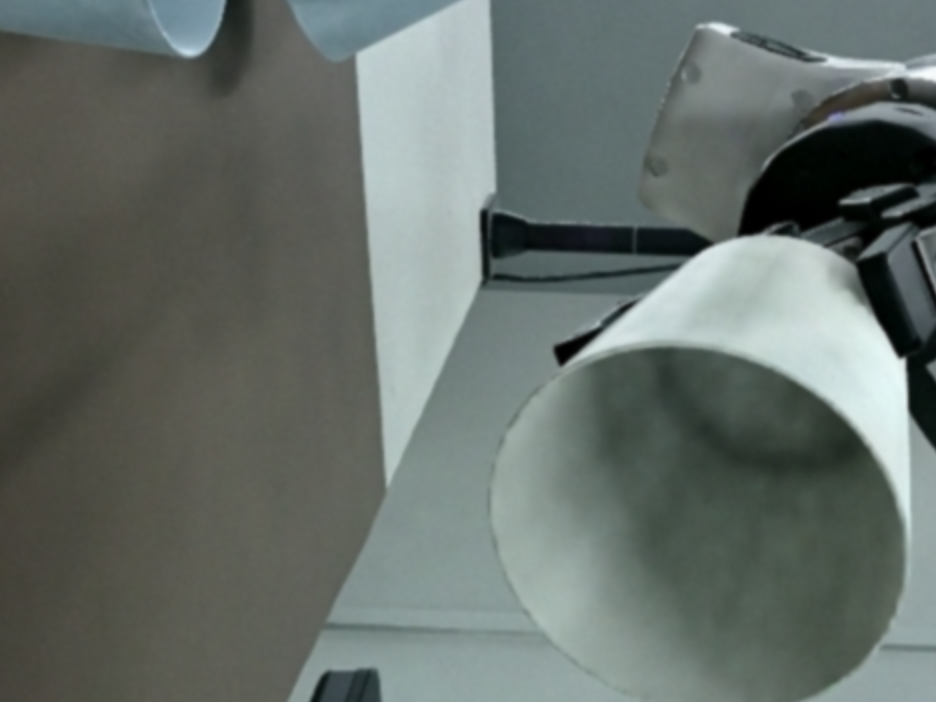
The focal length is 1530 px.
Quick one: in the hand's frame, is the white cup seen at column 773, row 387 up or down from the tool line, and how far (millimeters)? down 14
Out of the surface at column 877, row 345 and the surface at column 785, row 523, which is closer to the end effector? surface at column 877, row 345
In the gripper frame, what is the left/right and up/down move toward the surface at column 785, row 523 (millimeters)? right 13 and down 38
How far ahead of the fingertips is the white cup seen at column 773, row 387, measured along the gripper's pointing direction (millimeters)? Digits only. 153
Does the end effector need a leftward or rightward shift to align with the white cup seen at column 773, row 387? right
